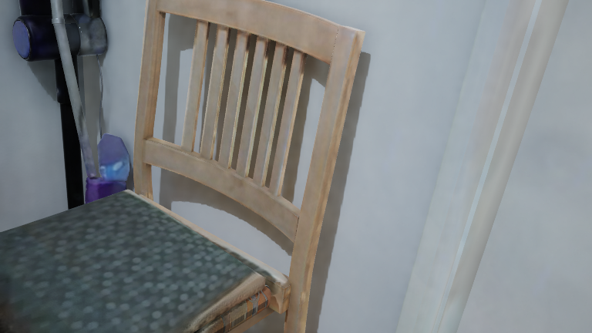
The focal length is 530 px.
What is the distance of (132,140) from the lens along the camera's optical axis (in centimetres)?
133.6

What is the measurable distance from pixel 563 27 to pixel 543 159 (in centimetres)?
20.0

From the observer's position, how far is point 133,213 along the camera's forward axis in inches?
38.88

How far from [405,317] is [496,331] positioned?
194 millimetres

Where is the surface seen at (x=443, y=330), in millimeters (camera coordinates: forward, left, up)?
(955, -266, -295)

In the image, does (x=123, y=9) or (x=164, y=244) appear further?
(x=123, y=9)

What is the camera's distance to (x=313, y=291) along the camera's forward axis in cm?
104.7

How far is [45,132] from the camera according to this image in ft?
4.55

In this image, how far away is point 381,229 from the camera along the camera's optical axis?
35.36 inches

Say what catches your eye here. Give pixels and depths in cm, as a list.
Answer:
- spray mop (110, 183): 132.7 cm
- wooden chair (296, 294): 94.3 cm

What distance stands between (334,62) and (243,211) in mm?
450

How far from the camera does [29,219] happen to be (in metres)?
1.45

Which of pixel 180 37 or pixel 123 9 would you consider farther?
pixel 123 9

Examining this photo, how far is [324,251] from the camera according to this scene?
1.00 meters

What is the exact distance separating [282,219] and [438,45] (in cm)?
39.4

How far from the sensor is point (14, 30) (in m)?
1.19

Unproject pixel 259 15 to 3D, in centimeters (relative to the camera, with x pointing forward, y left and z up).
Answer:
(91.2, 6.3, 26.0)

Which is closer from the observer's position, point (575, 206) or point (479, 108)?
point (479, 108)
